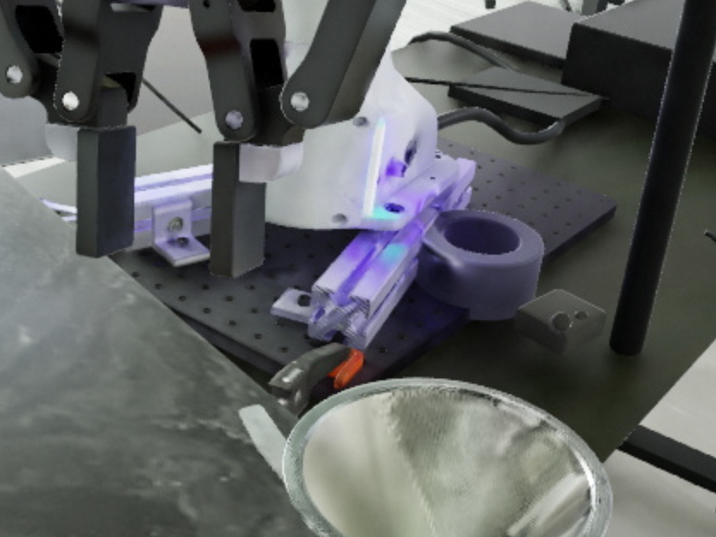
### Compute the norm of the vector from pixel (x=174, y=482) to the silver metal coffee dripper at (x=427, y=487). [millimetres] Leave out the unit.
125

### Estimate the camera's range to the silver metal coffee dripper at (x=427, y=487). [millimetres] Leave out the unit.
403

### Is it the case that pixel (x=133, y=14) lies farther from the camera than pixel (x=123, y=338)?
no

